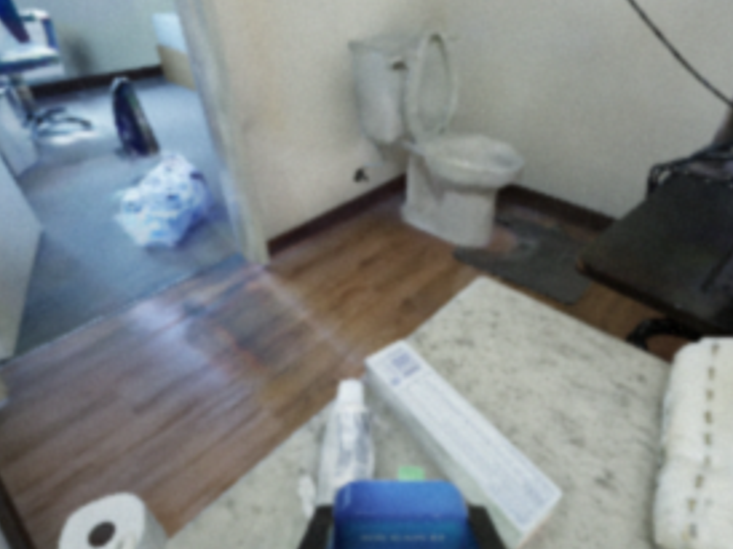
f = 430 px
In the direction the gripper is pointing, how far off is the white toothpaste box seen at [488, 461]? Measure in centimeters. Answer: about 10.9 centimeters
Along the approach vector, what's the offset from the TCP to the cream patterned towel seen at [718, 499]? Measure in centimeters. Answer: about 9.2 centimeters
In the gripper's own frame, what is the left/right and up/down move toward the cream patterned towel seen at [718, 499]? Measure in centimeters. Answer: right by 16.9 centimeters, then down by 2.5 centimeters
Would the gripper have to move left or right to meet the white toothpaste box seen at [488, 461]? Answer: right
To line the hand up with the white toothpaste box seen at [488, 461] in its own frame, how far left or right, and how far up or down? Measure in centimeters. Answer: right by 5.0 centimeters, then down by 1.0 centimeters
